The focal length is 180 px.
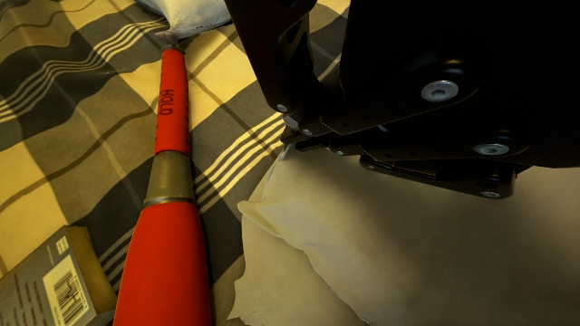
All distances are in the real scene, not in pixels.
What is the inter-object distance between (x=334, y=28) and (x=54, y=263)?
438 millimetres

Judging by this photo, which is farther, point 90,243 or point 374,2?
point 90,243

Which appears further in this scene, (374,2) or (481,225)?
(481,225)

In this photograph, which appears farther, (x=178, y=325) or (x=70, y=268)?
(x=70, y=268)

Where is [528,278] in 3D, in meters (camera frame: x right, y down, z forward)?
(0.185, 0.090, 0.137)

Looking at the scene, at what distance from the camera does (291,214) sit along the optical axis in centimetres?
13.2

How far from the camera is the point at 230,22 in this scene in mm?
314

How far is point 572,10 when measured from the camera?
24 mm

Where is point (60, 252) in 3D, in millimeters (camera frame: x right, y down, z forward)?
(-230, 89, 177)

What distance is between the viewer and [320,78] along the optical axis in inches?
9.43

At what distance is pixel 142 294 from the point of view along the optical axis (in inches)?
4.99

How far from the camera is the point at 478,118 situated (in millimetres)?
45

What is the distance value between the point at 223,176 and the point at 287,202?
106mm

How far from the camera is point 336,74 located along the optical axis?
0.073m

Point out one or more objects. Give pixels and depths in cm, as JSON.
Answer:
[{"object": "red bat", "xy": [149, 293], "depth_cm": 12.8}]

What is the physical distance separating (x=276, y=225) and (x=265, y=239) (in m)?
0.047

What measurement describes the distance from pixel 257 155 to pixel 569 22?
19.9 cm

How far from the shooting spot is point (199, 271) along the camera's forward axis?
0.507ft
